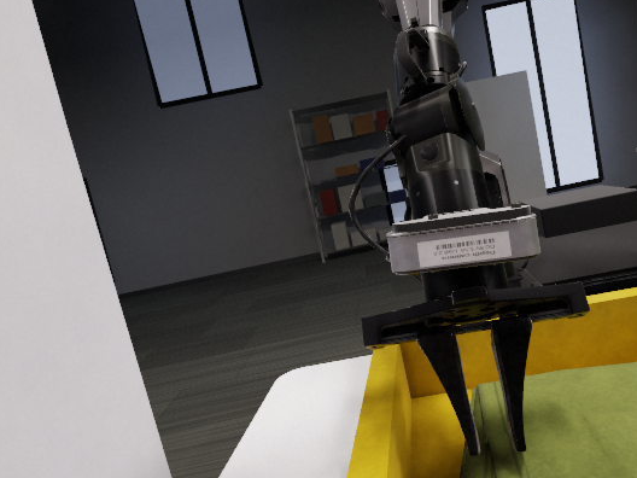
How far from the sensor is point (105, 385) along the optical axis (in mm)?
366

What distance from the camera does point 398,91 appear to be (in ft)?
1.252

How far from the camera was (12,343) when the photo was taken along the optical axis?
0.961ft

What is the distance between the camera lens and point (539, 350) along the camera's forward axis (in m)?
0.417

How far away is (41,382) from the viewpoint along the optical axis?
307 millimetres

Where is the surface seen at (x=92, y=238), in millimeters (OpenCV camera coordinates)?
(-166, -2, 393)

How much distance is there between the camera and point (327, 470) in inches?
15.08

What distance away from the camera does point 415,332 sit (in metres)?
0.315

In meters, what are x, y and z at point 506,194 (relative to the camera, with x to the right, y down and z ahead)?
(0.252, -0.059, 0.604)

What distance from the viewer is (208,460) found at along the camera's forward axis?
198.2cm

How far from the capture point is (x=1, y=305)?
0.292 m
